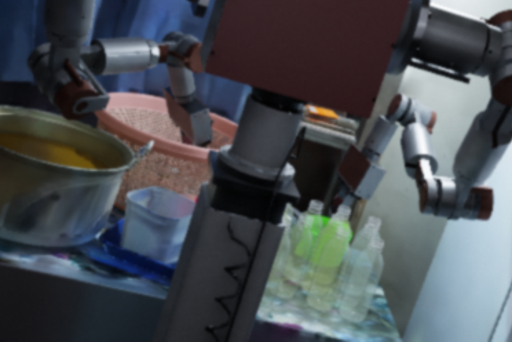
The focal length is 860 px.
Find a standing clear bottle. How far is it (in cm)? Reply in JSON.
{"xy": [358, 287], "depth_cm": 180.2}
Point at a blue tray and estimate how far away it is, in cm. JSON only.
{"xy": [139, 259], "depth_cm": 171.9}
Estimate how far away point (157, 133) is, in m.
2.240
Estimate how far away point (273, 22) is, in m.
1.353
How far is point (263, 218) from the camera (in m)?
1.449
